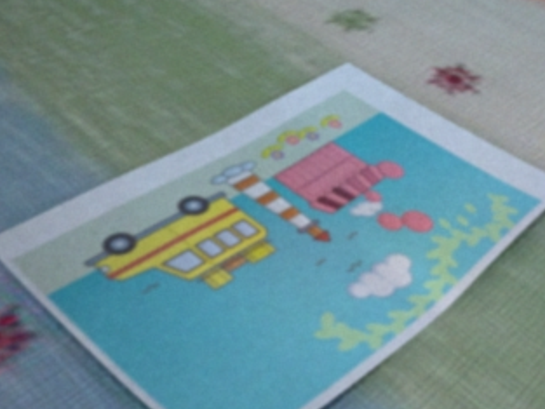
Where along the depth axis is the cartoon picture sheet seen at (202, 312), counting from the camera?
20.5 cm
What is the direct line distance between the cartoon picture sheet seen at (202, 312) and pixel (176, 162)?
6.7 cm
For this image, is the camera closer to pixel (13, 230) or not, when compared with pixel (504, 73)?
Yep
